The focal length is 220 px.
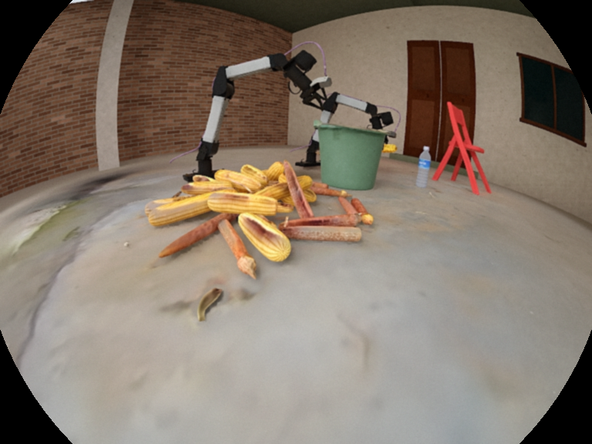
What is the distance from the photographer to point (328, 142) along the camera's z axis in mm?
792

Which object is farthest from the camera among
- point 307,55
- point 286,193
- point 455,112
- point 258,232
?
point 455,112

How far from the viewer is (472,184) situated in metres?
1.09

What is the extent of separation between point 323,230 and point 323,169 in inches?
21.03

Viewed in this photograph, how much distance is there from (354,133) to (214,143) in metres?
0.56

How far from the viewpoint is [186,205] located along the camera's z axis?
1.478 ft

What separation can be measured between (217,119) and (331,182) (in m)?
0.53

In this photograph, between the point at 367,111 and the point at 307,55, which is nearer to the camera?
the point at 307,55

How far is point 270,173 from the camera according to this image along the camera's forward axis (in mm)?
697

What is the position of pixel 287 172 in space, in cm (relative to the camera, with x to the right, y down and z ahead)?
(-2.0, -12.2, 52.5)

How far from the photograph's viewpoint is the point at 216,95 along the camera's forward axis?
72.0 cm

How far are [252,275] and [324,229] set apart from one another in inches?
6.91

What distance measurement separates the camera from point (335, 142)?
0.77 metres

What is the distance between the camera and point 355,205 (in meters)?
0.57

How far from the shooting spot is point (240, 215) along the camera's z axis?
42.8 cm

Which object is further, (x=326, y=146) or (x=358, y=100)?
(x=358, y=100)

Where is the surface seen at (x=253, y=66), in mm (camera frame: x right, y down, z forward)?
(-164, -596, 674)

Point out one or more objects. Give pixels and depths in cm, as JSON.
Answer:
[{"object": "stripped cob", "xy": [200, 231], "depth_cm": 38.3}, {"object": "red seat", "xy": [455, 141], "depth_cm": 118.9}, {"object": "clear water bottle", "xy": [421, 178], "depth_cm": 99.7}, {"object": "green bucket", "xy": [344, 163], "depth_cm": 78.8}]
